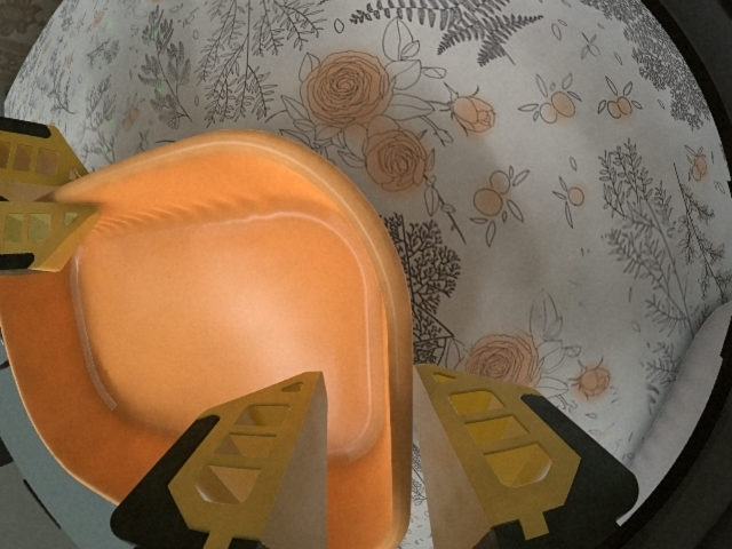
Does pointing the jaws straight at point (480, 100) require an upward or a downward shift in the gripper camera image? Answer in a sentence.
To aim directly at point (480, 100), the end effector must shift, in its own camera frame, up.
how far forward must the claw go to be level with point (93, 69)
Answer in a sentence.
Measured along the approach axis, the fingertips are short of point (93, 69) by 15.0 centimeters.
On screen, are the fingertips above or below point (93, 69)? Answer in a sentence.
In the picture, the fingertips are below point (93, 69).
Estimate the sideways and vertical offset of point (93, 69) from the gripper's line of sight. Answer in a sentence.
You point straight at point (93, 69) after moving 20.6 centimeters left and 14.0 centimeters up.
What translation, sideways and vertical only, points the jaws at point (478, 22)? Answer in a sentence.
Aligning the claw with point (478, 22) in the tool frame takes 5.6 centimeters right and 12.3 centimeters up.
